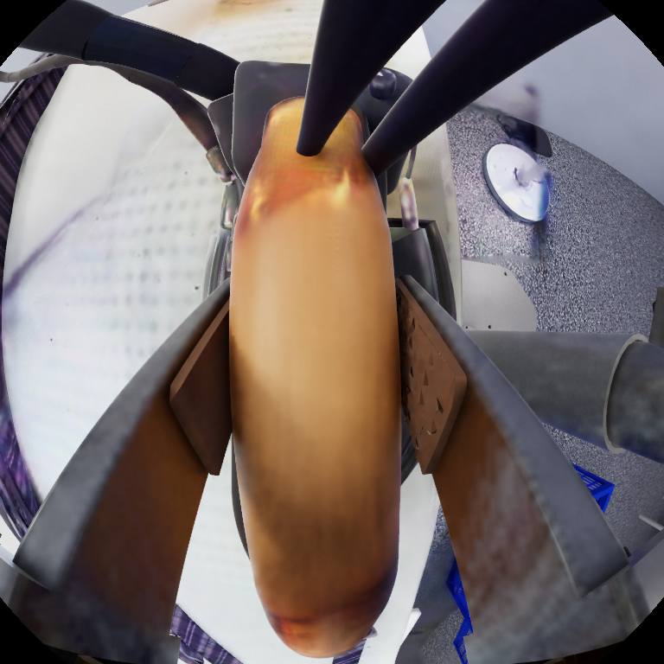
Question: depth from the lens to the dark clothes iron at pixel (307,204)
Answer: 5.3 cm

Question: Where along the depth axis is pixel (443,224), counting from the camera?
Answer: 23.3 cm

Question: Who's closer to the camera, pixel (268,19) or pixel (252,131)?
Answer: pixel (252,131)

